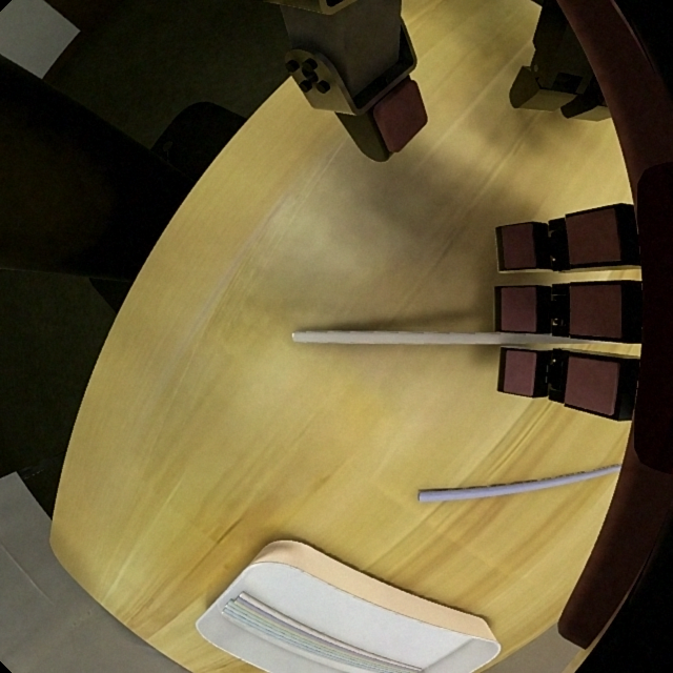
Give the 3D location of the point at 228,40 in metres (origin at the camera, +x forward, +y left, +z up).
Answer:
(0.955, 0.484, 1.329)

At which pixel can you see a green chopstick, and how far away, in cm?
(248,613), 24.4 cm

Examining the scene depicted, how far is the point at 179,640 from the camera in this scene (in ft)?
0.912

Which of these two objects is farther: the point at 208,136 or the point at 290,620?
the point at 208,136

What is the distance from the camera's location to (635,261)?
0.310 feet

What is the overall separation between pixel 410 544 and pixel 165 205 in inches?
16.04

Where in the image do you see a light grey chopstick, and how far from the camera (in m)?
(354, 338), 0.203 m

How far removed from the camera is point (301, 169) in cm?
22.0

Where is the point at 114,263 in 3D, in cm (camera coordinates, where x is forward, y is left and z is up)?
(27.4, 23.1, 7.6)

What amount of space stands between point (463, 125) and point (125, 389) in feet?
1.205

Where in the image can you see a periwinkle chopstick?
(519, 488)

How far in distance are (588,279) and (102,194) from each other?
406 millimetres

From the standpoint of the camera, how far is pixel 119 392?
0.251 meters

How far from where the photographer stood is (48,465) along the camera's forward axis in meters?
0.472

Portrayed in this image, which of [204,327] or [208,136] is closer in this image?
[204,327]

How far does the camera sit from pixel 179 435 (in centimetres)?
24.5

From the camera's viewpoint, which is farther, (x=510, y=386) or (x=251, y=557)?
(x=251, y=557)

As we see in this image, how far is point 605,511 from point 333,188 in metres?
0.387

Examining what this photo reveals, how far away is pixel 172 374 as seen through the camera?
0.795 feet

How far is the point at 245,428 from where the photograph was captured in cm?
23.7
